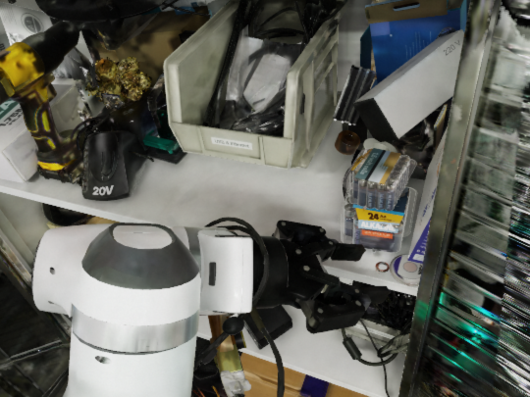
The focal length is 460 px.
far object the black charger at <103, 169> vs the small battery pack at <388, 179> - the black charger
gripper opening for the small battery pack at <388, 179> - 7.2 centimeters
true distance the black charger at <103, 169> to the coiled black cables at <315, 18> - 41.6 centimeters
